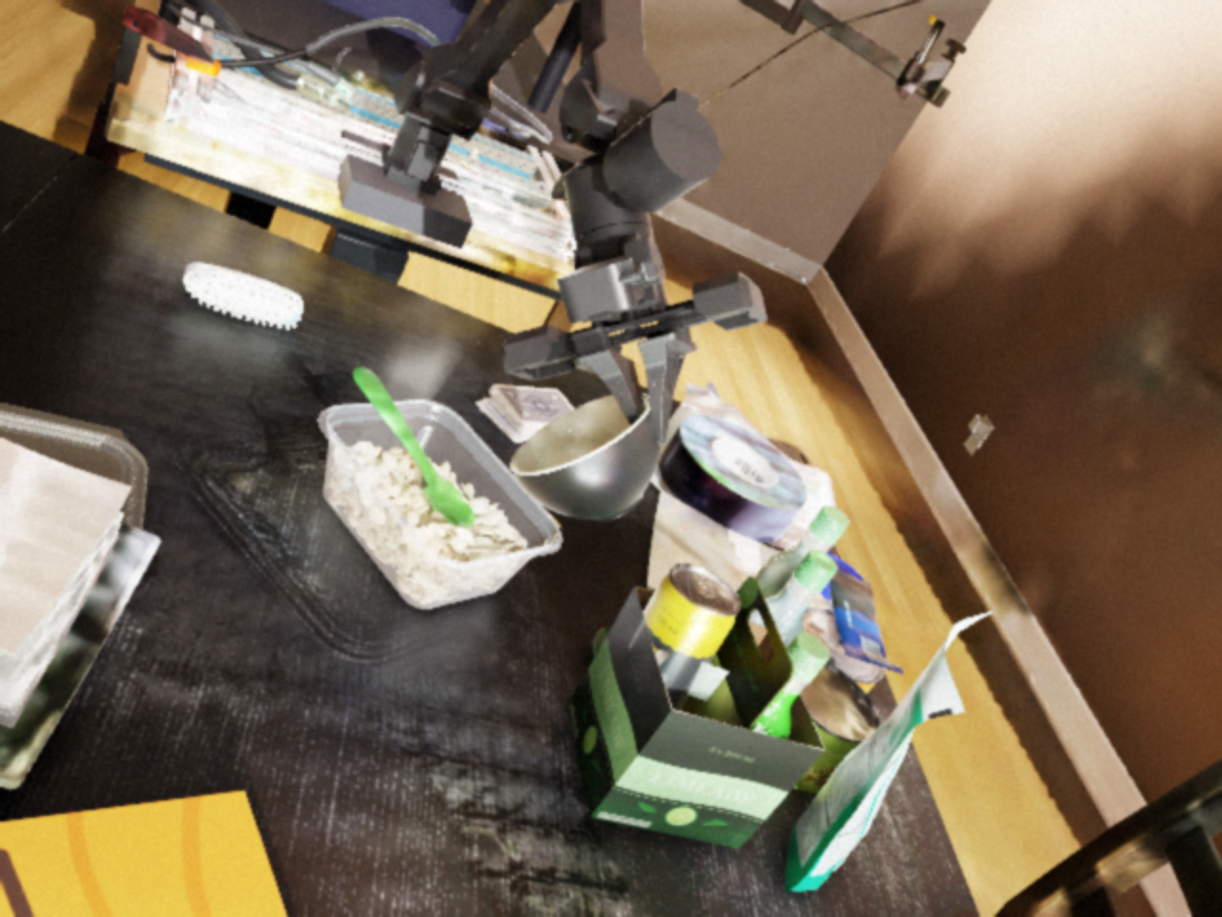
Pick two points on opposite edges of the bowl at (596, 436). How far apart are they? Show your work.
Physical span: about 9.8 cm
Edges: (531, 496), (654, 434)
Span in the image = sqrt((654 - 531)^2 + (496 - 434)^2) = 138 px
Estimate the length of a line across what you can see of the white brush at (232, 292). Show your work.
Physical span: about 10.7 cm
Edges: (183, 277), (301, 314)
Span in the image = sqrt((301 - 183)^2 + (314 - 277)^2) = 124 px
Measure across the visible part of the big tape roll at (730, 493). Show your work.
Physical span: about 15.1 cm
Edges: (670, 439), (797, 515)
Span in the image = sqrt((797 - 670)^2 + (515 - 439)^2) = 148 px
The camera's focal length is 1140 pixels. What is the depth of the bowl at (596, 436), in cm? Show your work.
Depth = focal length * physical span / span in the image = 1140 * 9.8 / 138 = 81.0 cm
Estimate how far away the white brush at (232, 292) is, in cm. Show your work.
Depth = focal length * physical span / span in the image = 1140 * 10.7 / 124 = 98.4 cm
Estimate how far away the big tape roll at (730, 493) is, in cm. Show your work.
Depth = focal length * physical span / span in the image = 1140 * 15.1 / 148 = 116.3 cm
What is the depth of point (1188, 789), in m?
1.221
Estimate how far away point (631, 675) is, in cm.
76.4
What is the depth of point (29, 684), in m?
0.578
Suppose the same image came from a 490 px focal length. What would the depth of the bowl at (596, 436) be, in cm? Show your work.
Depth = focal length * physical span / span in the image = 490 * 9.8 / 138 = 34.8 cm
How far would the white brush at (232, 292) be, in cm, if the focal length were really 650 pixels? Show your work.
Depth = focal length * physical span / span in the image = 650 * 10.7 / 124 = 56.1 cm
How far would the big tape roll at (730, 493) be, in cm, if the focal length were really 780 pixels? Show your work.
Depth = focal length * physical span / span in the image = 780 * 15.1 / 148 = 79.6 cm
